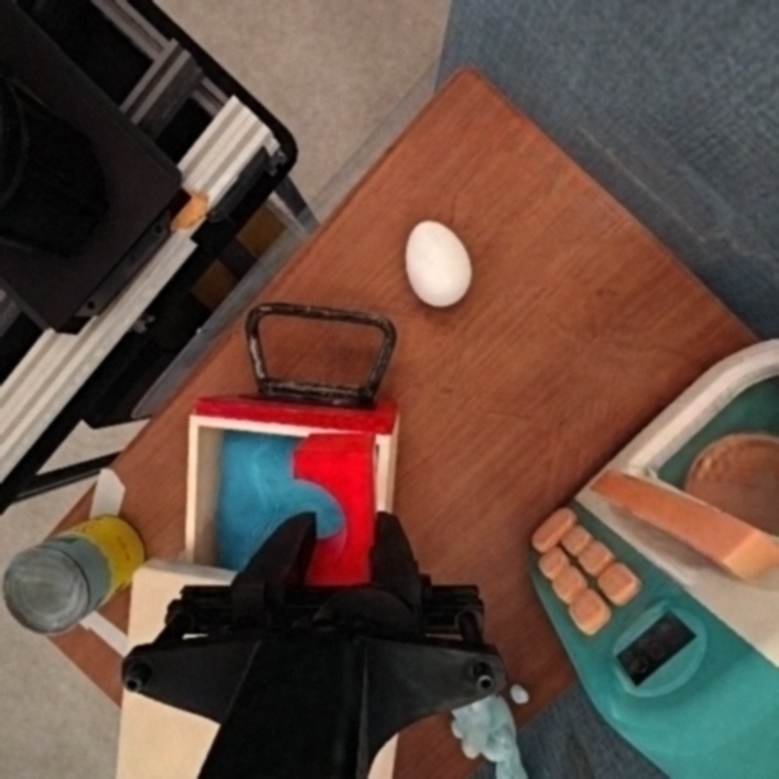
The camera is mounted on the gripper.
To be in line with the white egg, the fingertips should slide 44mm to the right.
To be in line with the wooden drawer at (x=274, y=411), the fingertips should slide 43mm to the left.
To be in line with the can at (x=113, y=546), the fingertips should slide 193mm to the left.
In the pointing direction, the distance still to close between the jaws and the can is 99mm.
